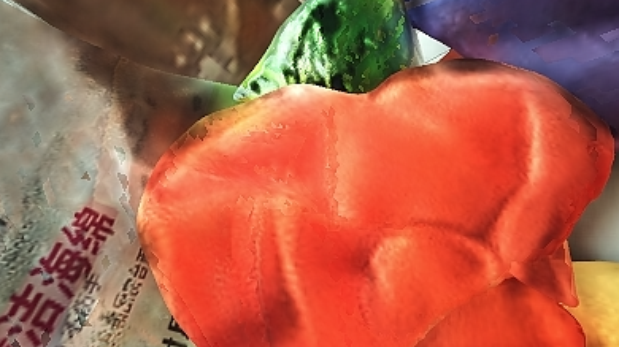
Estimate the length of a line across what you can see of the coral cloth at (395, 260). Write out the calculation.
Actual span ≈ 16.8 cm
Endpoints: (143, 249), (572, 268)
Apparent span = √((572 − 143)² + (268 − 249)²) = 429 px
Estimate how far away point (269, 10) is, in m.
0.281
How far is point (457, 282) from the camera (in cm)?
14.3
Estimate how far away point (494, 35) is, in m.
0.166
